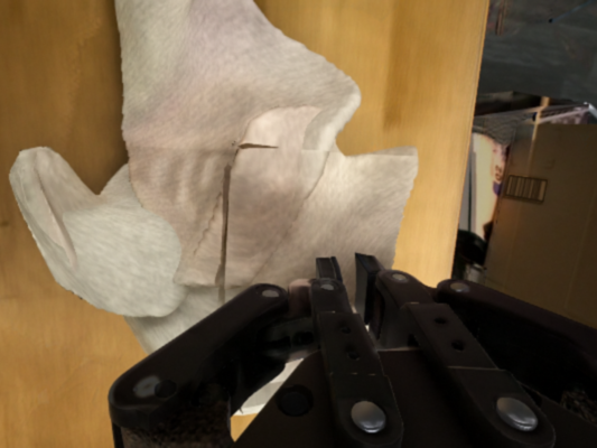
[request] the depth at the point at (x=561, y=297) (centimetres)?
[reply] Maybe 62.4 centimetres.
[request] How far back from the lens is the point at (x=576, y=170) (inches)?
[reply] The point at (x=576, y=170) sits about 23.4 inches away.
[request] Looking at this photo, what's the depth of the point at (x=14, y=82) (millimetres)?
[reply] I'd say 169 millimetres.
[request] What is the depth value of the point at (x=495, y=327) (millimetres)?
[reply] 111 millimetres from the camera.
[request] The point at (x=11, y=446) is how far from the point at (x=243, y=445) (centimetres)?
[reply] The distance is about 23.0 centimetres.
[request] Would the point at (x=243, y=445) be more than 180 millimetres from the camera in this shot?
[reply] no
